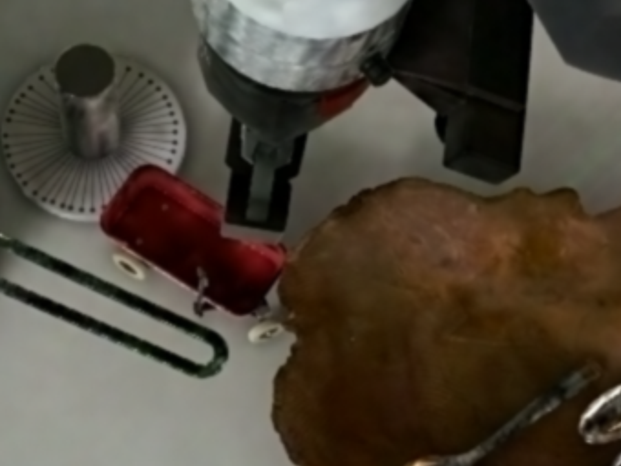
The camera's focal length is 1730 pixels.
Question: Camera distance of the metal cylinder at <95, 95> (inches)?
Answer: 35.5

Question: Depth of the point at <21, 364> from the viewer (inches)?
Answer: 37.0

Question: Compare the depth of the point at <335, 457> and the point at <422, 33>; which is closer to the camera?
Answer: point at <422, 33>

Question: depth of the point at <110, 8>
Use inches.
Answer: 40.2

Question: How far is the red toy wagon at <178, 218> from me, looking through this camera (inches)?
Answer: 37.3

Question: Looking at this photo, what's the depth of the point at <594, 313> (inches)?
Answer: 37.4

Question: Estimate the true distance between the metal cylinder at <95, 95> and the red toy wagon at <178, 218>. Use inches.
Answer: 3.4

